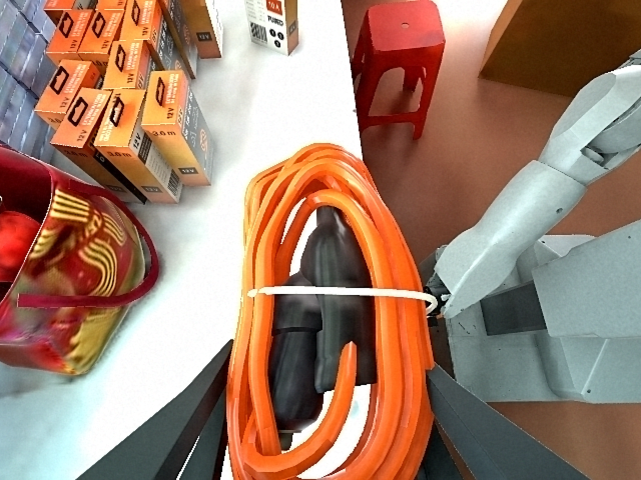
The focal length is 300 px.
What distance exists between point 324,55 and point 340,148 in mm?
706

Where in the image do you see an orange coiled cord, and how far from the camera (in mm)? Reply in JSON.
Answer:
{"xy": [309, 347], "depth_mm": 100}

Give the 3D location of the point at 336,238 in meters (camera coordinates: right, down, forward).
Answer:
(0.005, -0.001, 0.112)

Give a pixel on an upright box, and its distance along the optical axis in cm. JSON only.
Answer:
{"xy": [123, 149], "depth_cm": 41.6}

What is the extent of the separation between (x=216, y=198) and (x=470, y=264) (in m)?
0.497

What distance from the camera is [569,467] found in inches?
2.51

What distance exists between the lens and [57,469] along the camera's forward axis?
41.4 cm

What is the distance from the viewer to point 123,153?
0.424m

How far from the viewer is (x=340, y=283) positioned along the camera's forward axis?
0.343 ft

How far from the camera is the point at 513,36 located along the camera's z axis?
1506 mm

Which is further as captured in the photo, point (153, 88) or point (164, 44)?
point (164, 44)

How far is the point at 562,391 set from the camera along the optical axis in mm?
900

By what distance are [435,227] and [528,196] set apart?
0.881 m

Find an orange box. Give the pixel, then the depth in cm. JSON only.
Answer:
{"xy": [54, 98], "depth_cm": 43.6}

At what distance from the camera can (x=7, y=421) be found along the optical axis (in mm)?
431

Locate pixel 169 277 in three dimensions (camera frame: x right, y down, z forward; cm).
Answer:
(-26.4, 6.5, 51.7)

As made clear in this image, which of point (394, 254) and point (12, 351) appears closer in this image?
point (394, 254)

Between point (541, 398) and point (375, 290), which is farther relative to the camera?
point (541, 398)

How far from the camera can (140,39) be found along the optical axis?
0.485m

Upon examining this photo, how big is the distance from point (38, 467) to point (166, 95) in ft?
1.856
